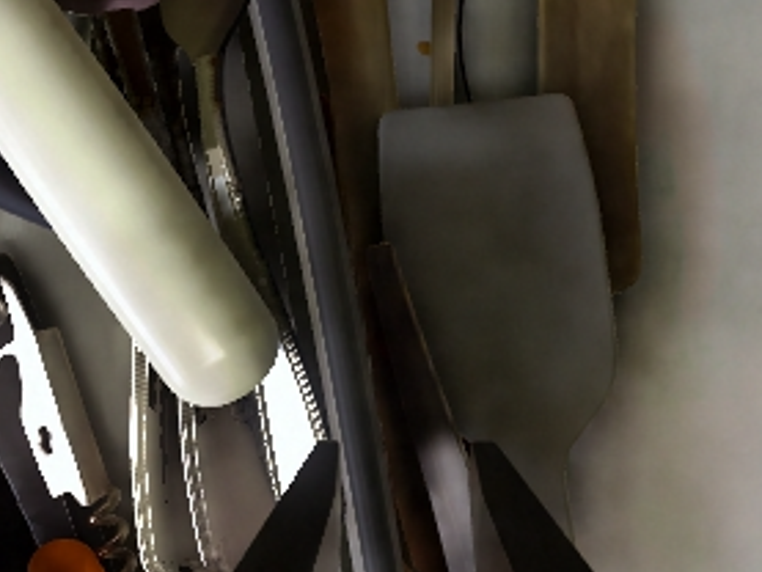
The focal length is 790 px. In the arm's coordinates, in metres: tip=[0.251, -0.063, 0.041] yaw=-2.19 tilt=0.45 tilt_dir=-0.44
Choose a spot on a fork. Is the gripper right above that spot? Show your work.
Fork: at (287, 413)
Going straight down, the gripper lands at: (417, 381)
Gap right in the image ≈ -0.031 m
Gap up in the image ≈ -0.008 m
Image right, in the arm's axes = (cos(yaw), sin(yaw)) = (cos(-2.19), sin(-2.19)) = (-0.580, -0.814)
Image up, in the arm's axes = (-sin(yaw), cos(yaw)) = (0.814, -0.580)
Move = gap right · image right + gap up · image up = -0.031 · (-0.580, -0.814) + (-0.008) · (0.814, -0.580) = (0.011, 0.030) m
New position = tip + move = (0.251, -0.063) + (0.011, 0.030) = (0.262, -0.033) m
Length of the move = √(0.011² + 0.030²) = 0.032 m
Lined up (within 0.02 m)? 0.032 ≥ 0.02, so no
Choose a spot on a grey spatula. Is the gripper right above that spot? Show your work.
Grey spatula: at (529, 254)
Going straight down, the gripper lands at: (417, 381)
Gap right in the image ≈ 0.028 m
Gap up in the image ≈ 0.032 m
Image right, in the arm's axes = (cos(yaw), sin(yaw)) = (cos(-2.19), sin(-2.19)) = (-0.580, -0.814)
Image up, in the arm's axes = (-sin(yaw), cos(yaw)) = (0.814, -0.580)
Move = gap right · image right + gap up · image up = 0.028 · (-0.580, -0.814) + 0.032 · (0.814, -0.580) = (0.010, -0.041) m
New position = tip + move = (0.251, -0.063) + (0.010, -0.041) = (0.261, -0.104) m
Length of the move = √(0.010² + (-0.041)²) = 0.042 m
Lined up (within 0.02 m)? 0.042 ≥ 0.02, so no
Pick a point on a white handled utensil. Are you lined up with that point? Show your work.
White handled utensil: at (37, 133)
Going straight down, the gripper lands at: (417, 381)
Gap right in the image ≈ -0.078 m
Gap up in the image ≈ 0.060 m
Image right, in the arm's axes = (cos(yaw), sin(yaw)) = (cos(-2.19), sin(-2.19)) = (-0.580, -0.814)
Image up, in the arm's axes = (-sin(yaw), cos(yaw)) = (0.814, -0.580)
Move = gap right · image right + gap up · image up = -0.078 · (-0.580, -0.814) + 0.060 · (0.814, -0.580) = (0.094, 0.029) m
New position = tip + move = (0.251, -0.063) + (0.094, 0.029) = (0.345, -0.034) m
Length of the move = √(0.094² + 0.029²) = 0.098 m
Lined up (within 0.02 m)? 0.098 ≥ 0.02, so no
